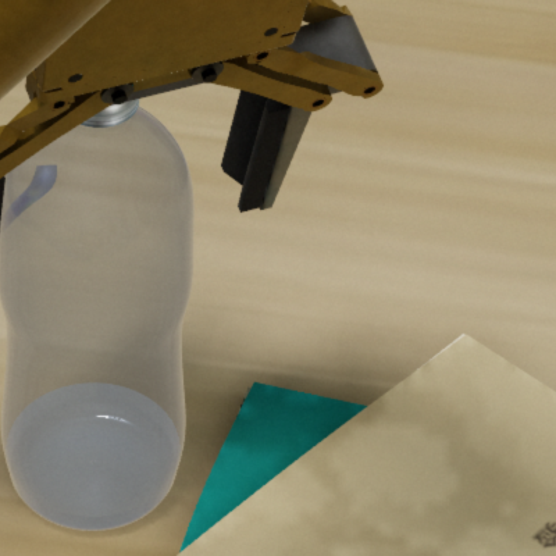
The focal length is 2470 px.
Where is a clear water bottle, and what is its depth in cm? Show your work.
Location: (85, 407)
Edge pixels: (4, 315), (183, 320)
Apparent size = √((183 − 4)² + (320 − 315)²) = 179 px
Physical size ≈ 6.3 cm
Distance = focal length × physical size / apparent size = 2470 × 6.3 / 179 = 86.9 cm
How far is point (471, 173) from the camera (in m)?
1.091
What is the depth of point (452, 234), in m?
1.064
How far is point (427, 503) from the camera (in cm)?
91.5
